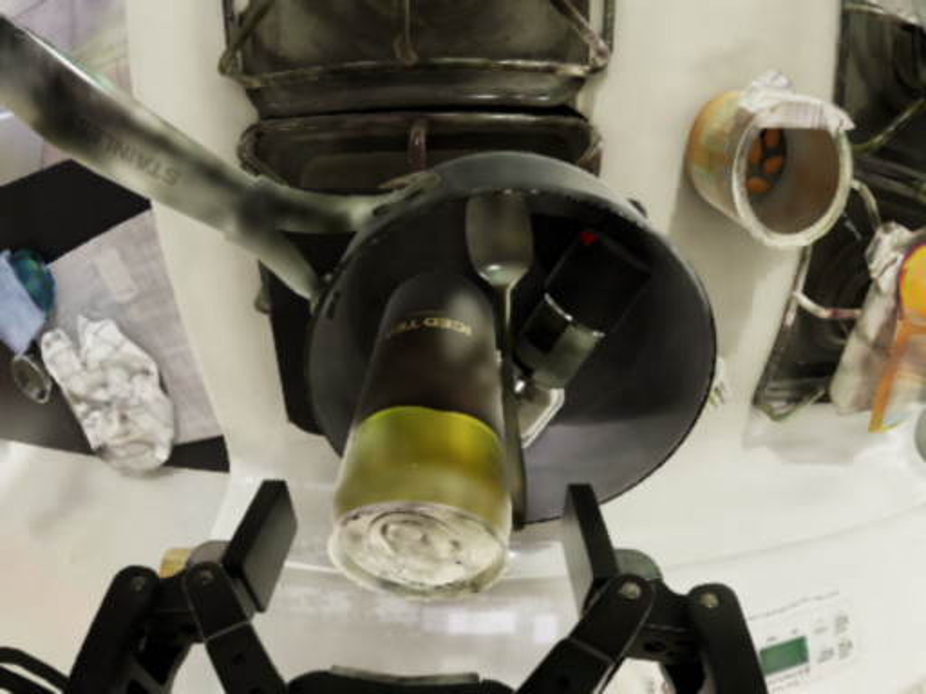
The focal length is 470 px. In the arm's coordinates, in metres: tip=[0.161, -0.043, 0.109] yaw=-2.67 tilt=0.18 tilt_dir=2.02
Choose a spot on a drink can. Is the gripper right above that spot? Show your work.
Drink can: pixel (425, 365)
Going straight down, the gripper lands at: (440, 316)
Gap right in the picture ≈ -0.001 m
Gap up in the picture ≈ 0.026 m (as if seen from straight overhead; perspective puts the point's pixel below the landing spot)
Picture right, in the arm's axes = (cos(yaw), sin(yaw)) = (cos(-2.67), sin(-2.67)) = (-0.891, -0.454)
Picture up, in the arm's axes = (-sin(yaw), cos(yaw)) = (0.454, -0.891)
Move = gap right * picture right + gap up * picture up = -0.001 * (-0.891, -0.454) + 0.026 * (0.454, -0.891) = (0.013, -0.023) m
Target = tip + move = (0.161, -0.043) + (0.013, -0.023) = (0.174, -0.066) m
Length of the move = sqrt(0.013^2 + (-0.023)^2) = 0.026 m
Lined up (within 0.02 m)? 0.026 >= 0.02, so no
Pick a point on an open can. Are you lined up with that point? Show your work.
Open can: pixel (729, 116)
Going straight down, the gripper lands at: (440, 316)
Gap right in the picture ≈ 0.155 m
Gap up in the picture ≈ 0.112 m
Picture right, in the arm's axes = (cos(yaw), sin(yaw)) = (cos(-2.67), sin(-2.67)) = (-0.891, -0.454)
Picture up, in the arm's axes = (-sin(yaw), cos(yaw)) = (0.454, -0.891)
Move = gap right * picture right + gap up * picture up = 0.155 * (-0.891, -0.454) + 0.112 * (0.454, -0.891) = (-0.087, -0.170) m
Target = tip + move = (0.161, -0.043) + (-0.087, -0.170) = (0.074, -0.213) m
Length of the move = sqrt((-0.087)^2 + (-0.170)^2) = 0.191 m
Lined up (within 0.02 m)? 0.191 >= 0.02, so no
